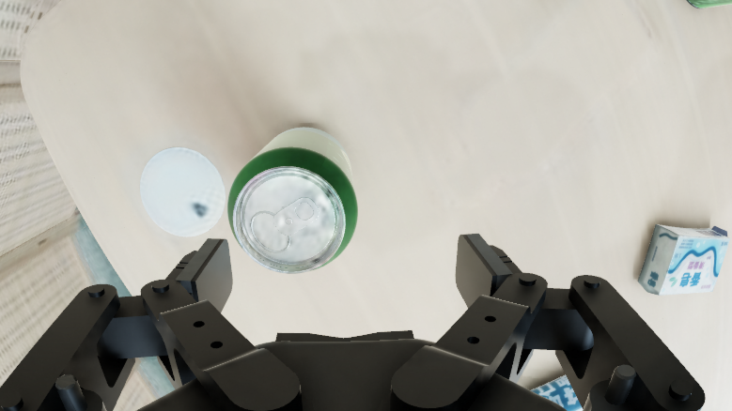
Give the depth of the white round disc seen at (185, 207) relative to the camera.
That's 29.9 cm.
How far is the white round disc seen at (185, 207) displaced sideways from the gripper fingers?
12.0 cm to the left, more or less.
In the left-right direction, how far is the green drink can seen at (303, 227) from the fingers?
From here, 1.9 cm to the left.
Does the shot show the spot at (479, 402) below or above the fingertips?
In the shot, the spot at (479, 402) is below the fingertips.
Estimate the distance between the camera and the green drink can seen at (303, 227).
The camera is 19.0 cm from the green drink can seen at (303, 227).
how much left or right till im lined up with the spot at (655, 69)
About 27.9 cm to the right.
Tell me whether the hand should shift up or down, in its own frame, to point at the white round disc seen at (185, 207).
To aim directly at the white round disc seen at (185, 207), the end effector must shift, in its own frame, down.
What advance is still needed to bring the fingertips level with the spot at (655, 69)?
The spot at (655, 69): 15.2 cm.
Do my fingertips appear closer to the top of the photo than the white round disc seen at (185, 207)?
No.
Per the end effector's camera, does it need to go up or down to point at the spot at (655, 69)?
Head up to aim at the spot at (655, 69).
